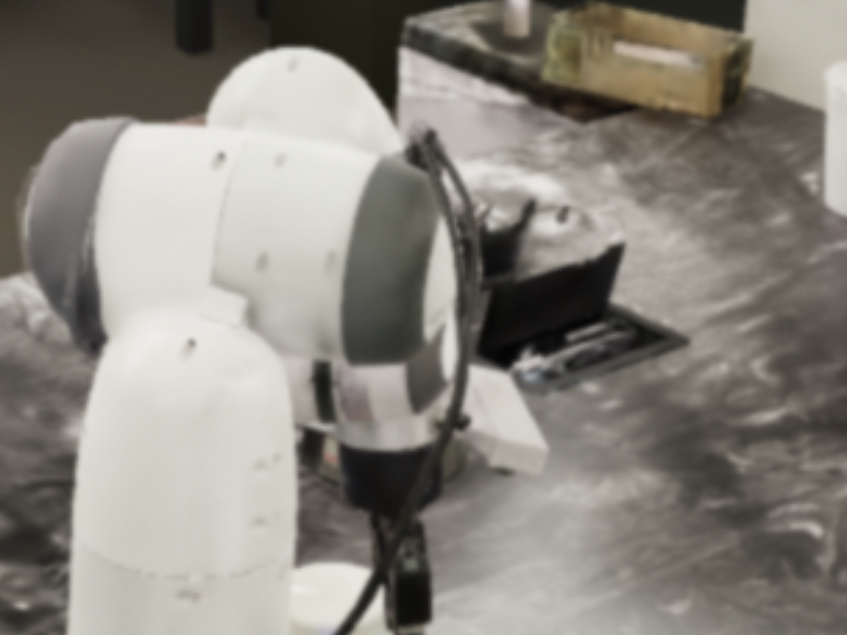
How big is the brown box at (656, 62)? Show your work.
Actual size: about 27.9 cm
Edges: (546, 38), (746, 82)
Size in pixels = sqrt((746 - 546)^2 + (82 - 38)^2) = 205 px
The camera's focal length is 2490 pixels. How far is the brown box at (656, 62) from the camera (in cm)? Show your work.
Distance from the camera = focal length * actual size / size in pixels = 2490 * 27.9 / 205 = 338.9 cm
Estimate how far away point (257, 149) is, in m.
1.221
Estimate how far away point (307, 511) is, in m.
2.317
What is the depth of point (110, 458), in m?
1.179
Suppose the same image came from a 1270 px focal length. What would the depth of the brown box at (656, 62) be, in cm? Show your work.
Distance from the camera = focal length * actual size / size in pixels = 1270 * 27.9 / 205 = 172.8 cm
